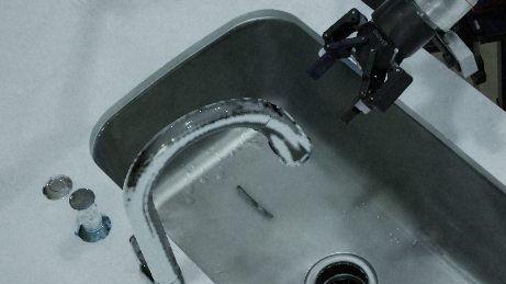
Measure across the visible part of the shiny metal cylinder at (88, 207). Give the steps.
Actual span ~ 3.1 cm
Opposite edges: (76, 214), (96, 204)
Span in pixels = sqrt((96 - 76)**2 + (214 - 204)**2) = 22 px
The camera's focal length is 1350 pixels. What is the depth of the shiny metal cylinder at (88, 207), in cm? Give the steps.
Distance from the camera = focal length * actual span / span in pixels = 1350 * 3.1 / 22 = 190.2 cm
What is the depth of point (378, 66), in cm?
168.7
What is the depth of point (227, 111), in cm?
159.5
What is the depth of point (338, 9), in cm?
217.4
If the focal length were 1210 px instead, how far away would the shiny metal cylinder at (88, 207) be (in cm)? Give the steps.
Distance from the camera = focal length * actual span / span in pixels = 1210 * 3.1 / 22 = 170.5 cm
